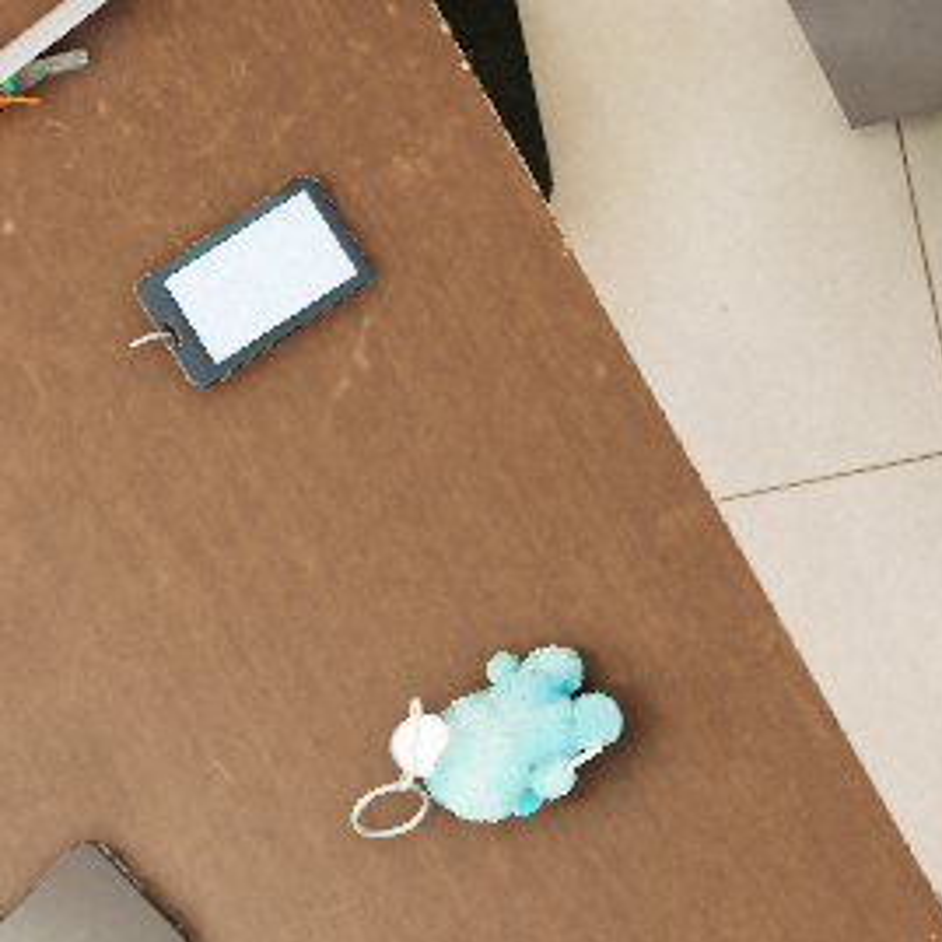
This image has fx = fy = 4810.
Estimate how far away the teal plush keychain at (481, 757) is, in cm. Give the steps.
Real span ≈ 6.3 cm
Opposite edges: (451, 704), (512, 812)
Span in the image = sqrt((512 - 451)^2 + (812 - 704)^2) = 124 px
Distance from the camera = focal length * real span / span in the image = 4810 * 6.3 / 124 = 244.4 cm
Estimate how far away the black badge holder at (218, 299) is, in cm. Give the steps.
Real span ≈ 6.8 cm
Opposite edges: (201, 238), (271, 346)
Span in the image = sqrt((271 - 201)^2 + (346 - 238)^2) = 129 px
Distance from the camera = focal length * real span / span in the image = 4810 * 6.8 / 129 = 253.6 cm
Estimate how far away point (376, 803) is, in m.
2.464
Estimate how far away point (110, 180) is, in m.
2.511
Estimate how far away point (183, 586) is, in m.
2.485
